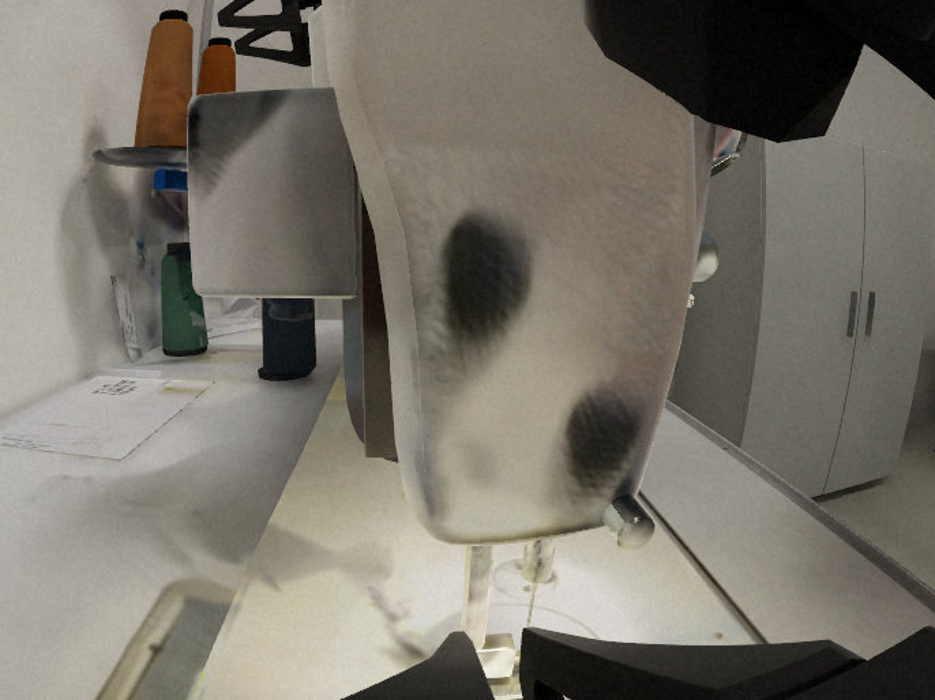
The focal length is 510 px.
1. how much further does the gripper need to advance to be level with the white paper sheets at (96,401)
About 242 millimetres, forward only.
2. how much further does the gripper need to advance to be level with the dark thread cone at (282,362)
About 309 millimetres, forward only.
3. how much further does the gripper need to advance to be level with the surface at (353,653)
About 39 millimetres, forward only.
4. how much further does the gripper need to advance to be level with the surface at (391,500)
About 134 millimetres, forward only.
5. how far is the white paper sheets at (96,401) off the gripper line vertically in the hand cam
Estimate: 38 millimetres up.
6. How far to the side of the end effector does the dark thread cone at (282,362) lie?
Estimate: 126 millimetres left.
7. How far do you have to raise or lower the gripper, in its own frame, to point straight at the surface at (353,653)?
Move the gripper 23 millimetres down.
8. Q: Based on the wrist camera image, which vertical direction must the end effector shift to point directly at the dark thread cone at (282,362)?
Should be up.
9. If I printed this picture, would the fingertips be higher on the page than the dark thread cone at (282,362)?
No.
